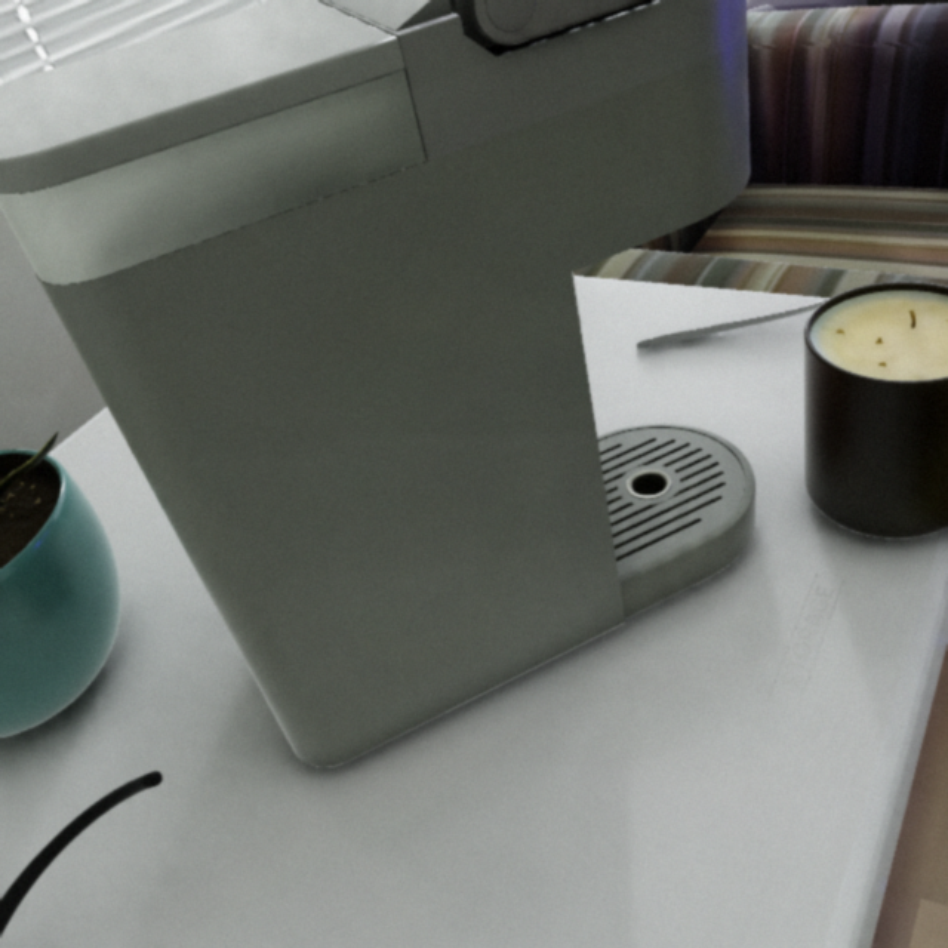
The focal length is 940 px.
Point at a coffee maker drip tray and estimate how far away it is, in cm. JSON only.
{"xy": [640, 588], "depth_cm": 45.9}
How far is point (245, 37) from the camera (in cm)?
31.8
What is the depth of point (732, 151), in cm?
35.5
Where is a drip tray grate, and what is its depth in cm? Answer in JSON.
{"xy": [637, 479], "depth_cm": 51.1}
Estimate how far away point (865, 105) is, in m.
1.268
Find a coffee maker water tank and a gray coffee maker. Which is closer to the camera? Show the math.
Coffee maker water tank: at (211, 194), depth ≈ 28.1 cm
Gray coffee maker: at (464, 507), depth ≈ 38.5 cm
Depths: 28.1 < 38.5
Closer to the camera: coffee maker water tank
